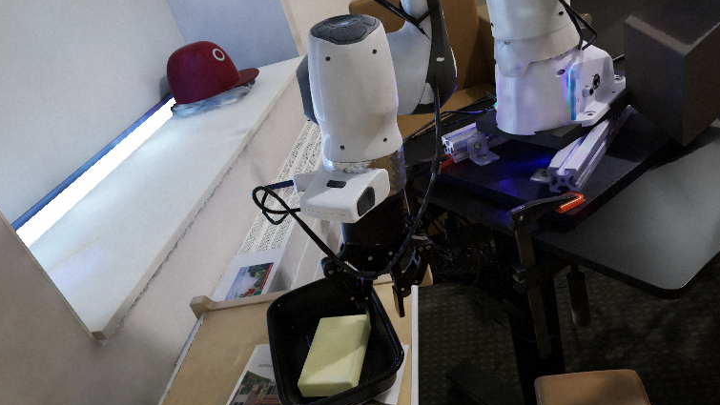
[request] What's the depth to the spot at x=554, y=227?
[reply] 70.9 centimetres
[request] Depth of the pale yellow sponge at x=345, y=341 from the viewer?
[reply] 65.2 centimetres
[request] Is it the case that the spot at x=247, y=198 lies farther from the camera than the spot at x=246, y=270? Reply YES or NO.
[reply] YES
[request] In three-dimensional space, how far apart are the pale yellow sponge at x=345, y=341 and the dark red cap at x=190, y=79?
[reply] 114.4 centimetres
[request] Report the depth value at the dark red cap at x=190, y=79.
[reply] 154.4 centimetres
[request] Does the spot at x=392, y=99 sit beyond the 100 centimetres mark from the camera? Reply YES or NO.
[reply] NO
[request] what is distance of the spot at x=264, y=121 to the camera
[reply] 144.2 centimetres
